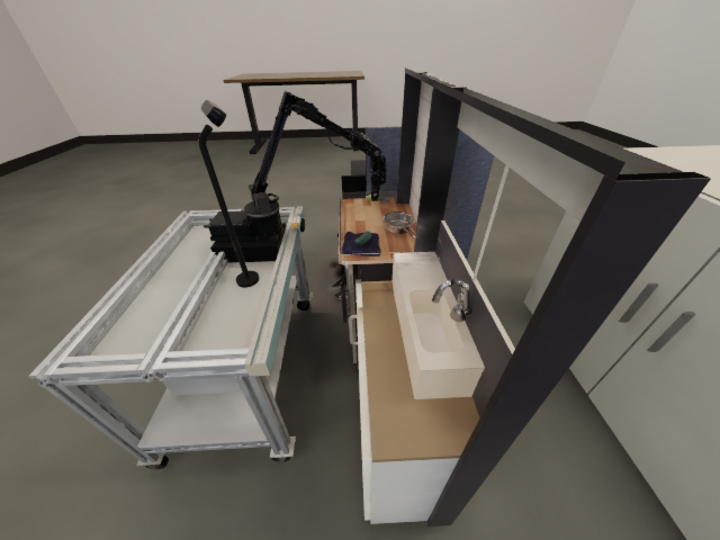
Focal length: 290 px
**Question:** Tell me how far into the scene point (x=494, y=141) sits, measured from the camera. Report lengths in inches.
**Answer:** 17.1

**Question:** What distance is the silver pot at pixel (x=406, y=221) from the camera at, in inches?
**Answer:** 36.8

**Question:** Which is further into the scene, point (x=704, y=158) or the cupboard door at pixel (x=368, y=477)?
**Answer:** point (x=704, y=158)

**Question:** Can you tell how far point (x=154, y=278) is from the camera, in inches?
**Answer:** 31.9

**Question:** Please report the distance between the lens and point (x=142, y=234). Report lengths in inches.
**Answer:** 76.1

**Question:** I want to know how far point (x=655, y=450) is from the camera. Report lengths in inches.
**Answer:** 29.6

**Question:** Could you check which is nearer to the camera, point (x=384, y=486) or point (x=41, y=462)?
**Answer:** point (x=384, y=486)

